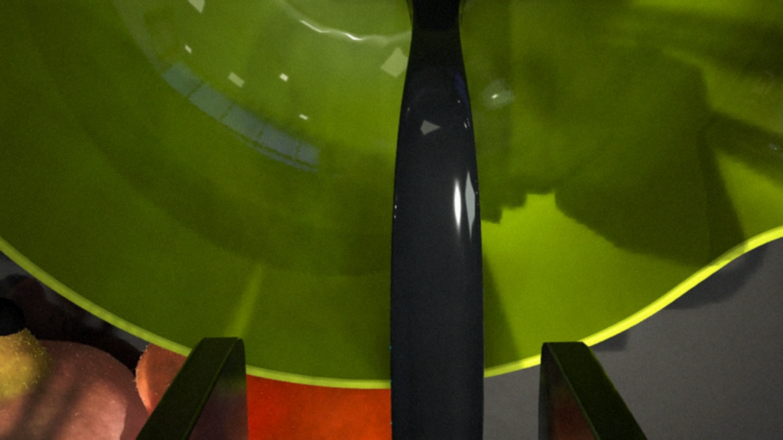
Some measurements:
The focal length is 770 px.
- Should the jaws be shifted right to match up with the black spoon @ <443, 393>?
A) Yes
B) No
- A) Yes
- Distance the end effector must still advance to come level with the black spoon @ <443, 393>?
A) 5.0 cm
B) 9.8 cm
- A) 5.0 cm
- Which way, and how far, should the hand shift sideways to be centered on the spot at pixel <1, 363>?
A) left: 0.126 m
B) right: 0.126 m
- A) left: 0.126 m
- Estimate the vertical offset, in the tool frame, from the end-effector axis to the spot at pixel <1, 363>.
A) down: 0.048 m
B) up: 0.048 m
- A) down: 0.048 m
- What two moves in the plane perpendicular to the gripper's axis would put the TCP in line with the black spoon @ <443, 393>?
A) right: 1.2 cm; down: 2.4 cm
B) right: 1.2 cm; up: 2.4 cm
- A) right: 1.2 cm; down: 2.4 cm
